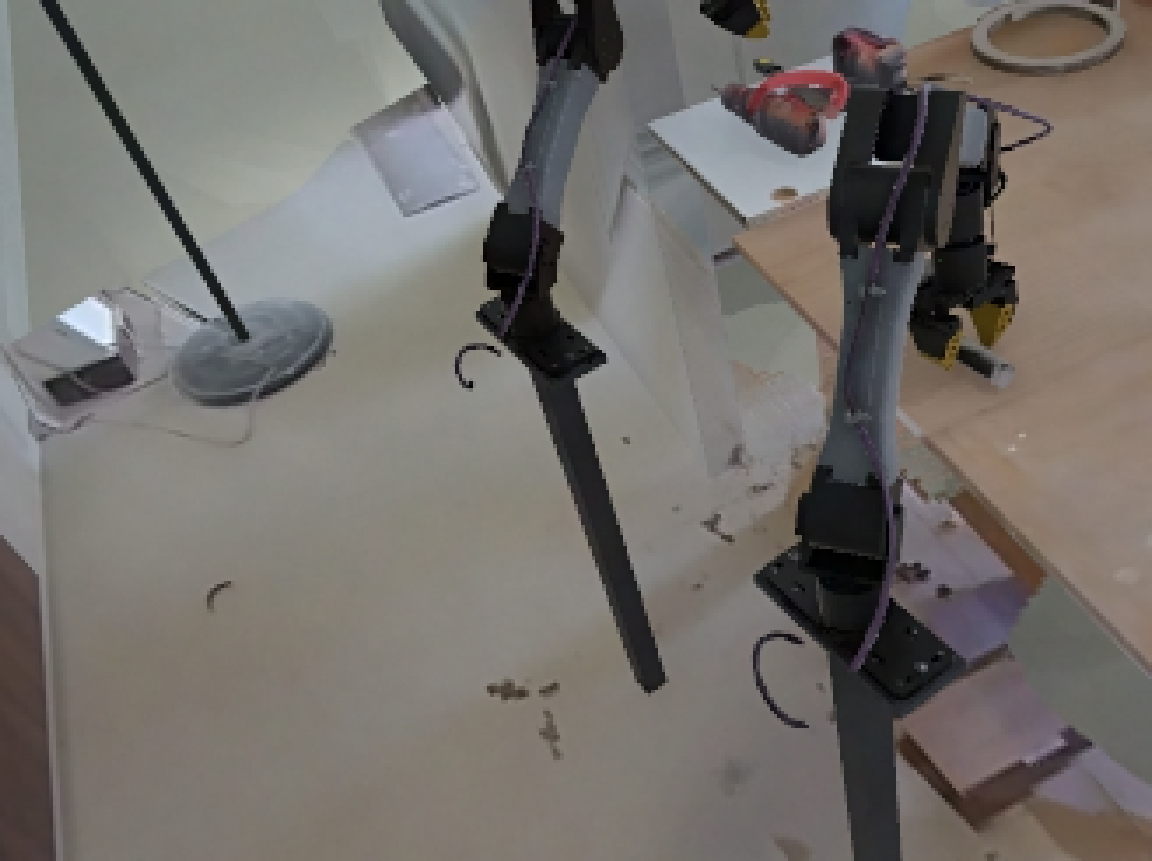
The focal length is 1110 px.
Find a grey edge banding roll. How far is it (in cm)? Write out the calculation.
Position in the image: (1080, 8)
Edges: (974, 35), (1127, 35)
Apparent size = 1127 - 974 = 153 px
True size ~ 23.3 cm
Depth = focal length * true size / apparent size = 1110 * 23.3 / 153 = 169.0 cm
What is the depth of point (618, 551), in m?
1.706
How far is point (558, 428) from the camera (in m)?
1.505
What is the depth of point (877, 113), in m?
0.895
